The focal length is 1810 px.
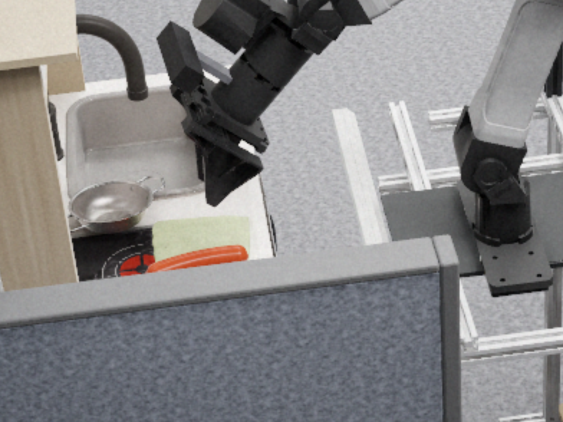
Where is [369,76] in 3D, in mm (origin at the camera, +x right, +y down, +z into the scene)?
(171, -261, 3519)

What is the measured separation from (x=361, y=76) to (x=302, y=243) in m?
0.530

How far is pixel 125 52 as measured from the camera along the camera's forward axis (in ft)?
7.073

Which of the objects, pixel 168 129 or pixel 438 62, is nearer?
pixel 168 129

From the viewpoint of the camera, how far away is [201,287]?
5.290 ft

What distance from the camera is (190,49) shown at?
185.3 centimetres

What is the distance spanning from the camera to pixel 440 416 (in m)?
1.726

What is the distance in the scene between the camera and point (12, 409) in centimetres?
165.9

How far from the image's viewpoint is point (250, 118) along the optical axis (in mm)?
1887

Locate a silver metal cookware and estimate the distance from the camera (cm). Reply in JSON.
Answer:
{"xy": [131, 207], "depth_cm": 213.7}

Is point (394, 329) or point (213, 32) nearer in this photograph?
point (394, 329)

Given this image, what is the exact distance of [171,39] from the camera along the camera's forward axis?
185.8 cm

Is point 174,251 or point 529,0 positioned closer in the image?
point 529,0

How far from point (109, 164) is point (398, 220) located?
0.442 meters

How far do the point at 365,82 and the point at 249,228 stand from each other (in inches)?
57.15

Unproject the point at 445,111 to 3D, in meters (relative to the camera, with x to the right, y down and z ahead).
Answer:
(0.208, -0.126, 2.291)

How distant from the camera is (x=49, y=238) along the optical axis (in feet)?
5.703

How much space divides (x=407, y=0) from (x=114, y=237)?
1770 mm
